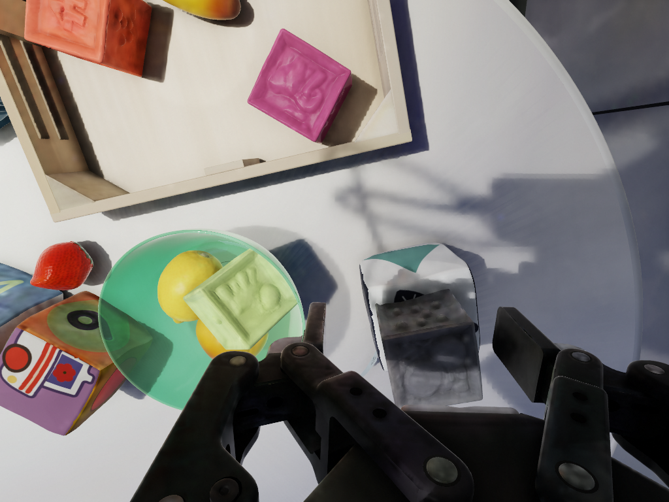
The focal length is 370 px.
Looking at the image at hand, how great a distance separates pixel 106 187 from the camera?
311 millimetres

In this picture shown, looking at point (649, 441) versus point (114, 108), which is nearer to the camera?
point (649, 441)

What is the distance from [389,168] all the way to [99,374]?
0.950 ft

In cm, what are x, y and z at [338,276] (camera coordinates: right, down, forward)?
(0.3, 2.4, 34.3)

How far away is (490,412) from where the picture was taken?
95 millimetres

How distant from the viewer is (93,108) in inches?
12.13

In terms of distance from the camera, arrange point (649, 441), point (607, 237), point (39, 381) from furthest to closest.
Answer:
point (607, 237) → point (39, 381) → point (649, 441)

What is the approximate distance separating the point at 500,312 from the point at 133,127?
1.034 feet

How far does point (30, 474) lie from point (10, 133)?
0.38 meters

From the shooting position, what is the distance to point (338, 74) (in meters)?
0.25

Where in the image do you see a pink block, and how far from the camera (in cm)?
(317,85), 25.0 cm

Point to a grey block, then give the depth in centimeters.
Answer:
[418,330], 21.3 centimeters

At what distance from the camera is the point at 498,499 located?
0.07 meters

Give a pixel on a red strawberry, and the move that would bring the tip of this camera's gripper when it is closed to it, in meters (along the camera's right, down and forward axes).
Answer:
[52,262], offset (-0.268, -0.021, 0.134)

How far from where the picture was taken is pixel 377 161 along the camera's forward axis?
0.31m

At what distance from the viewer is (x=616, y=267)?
0.33 meters

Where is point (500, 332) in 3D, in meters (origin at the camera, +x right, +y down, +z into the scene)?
(0.070, 0.035, 0.156)

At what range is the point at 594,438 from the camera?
0.253 ft

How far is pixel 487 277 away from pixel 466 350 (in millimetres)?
140

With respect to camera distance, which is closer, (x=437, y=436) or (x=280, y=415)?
(x=437, y=436)
